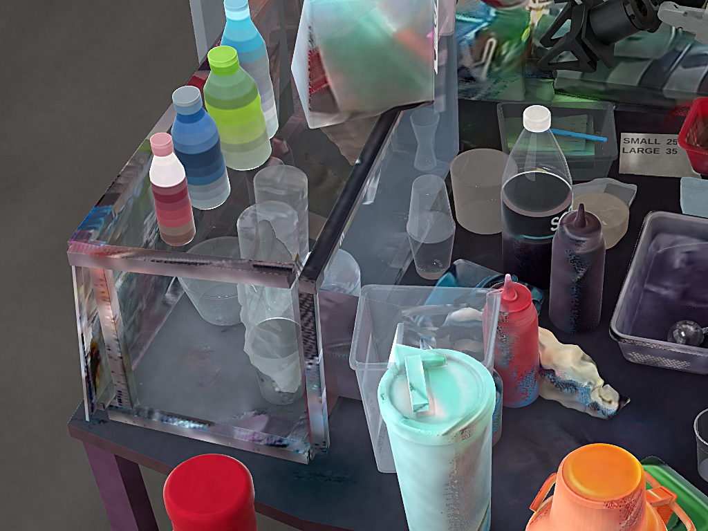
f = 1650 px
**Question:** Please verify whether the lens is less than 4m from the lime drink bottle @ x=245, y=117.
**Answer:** Yes.

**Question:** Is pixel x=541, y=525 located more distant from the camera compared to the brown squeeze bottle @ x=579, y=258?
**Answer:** No.

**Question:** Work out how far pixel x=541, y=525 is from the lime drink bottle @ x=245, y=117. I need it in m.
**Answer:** Approx. 0.60m.

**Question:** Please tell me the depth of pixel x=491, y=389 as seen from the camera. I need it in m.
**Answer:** Approx. 1.76m.

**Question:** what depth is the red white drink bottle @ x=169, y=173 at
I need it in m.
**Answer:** Approx. 1.78m.

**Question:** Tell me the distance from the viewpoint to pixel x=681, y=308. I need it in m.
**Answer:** Approx. 2.13m.

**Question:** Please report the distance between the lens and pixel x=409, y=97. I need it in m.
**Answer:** Approx. 2.00m.

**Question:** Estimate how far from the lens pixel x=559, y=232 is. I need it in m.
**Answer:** Approx. 2.05m.

